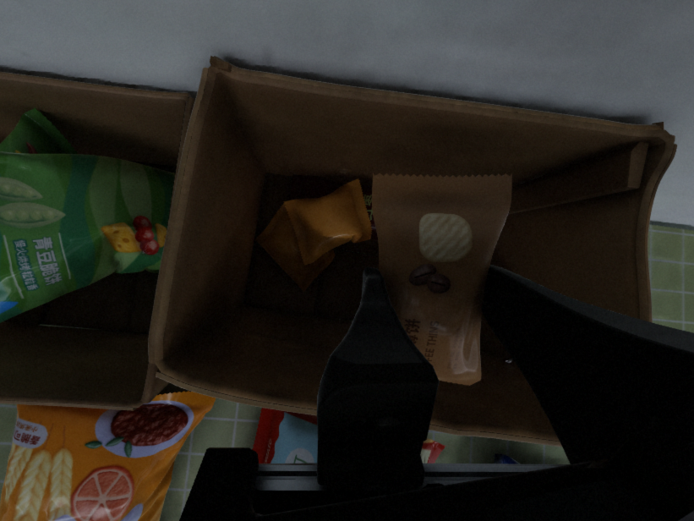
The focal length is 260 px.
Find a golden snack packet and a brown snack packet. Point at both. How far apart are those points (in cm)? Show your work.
Golden snack packet: pixel (330, 224), depth ≈ 24.2 cm
Brown snack packet: pixel (426, 219), depth ≈ 10.3 cm
Offset in the image plane ≈ 3.5 cm
Depth offset = 24.2 − 10.3 = 13.9 cm
Total distance = √(offset in the image plane² + depth offset²) = √(3.5² + 13.9²) = 14.3 cm
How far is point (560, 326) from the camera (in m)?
0.08
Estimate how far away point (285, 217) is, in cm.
27.1
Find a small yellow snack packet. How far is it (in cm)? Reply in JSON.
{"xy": [273, 240], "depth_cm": 28.2}
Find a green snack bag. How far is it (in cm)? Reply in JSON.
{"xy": [4, 216], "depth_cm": 16.9}
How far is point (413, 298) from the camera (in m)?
0.10
